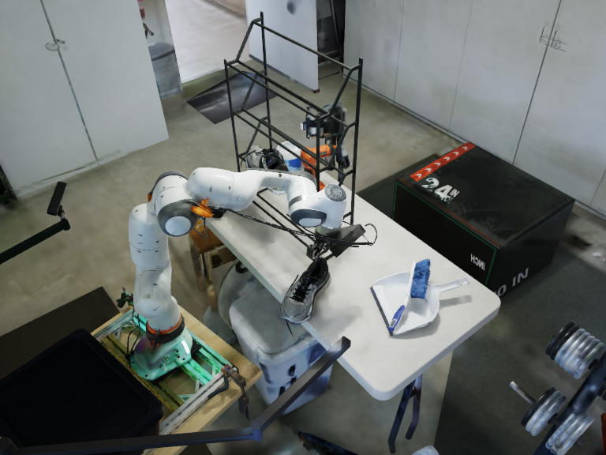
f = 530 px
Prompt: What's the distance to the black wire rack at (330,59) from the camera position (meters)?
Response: 1.66 metres

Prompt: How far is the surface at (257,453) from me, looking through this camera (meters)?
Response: 2.40 metres

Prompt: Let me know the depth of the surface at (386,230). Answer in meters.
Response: 2.21 metres

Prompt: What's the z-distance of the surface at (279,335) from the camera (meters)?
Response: 2.14 metres

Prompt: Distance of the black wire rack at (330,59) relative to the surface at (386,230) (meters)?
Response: 0.81 metres

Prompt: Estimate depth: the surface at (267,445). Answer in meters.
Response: 2.42 metres

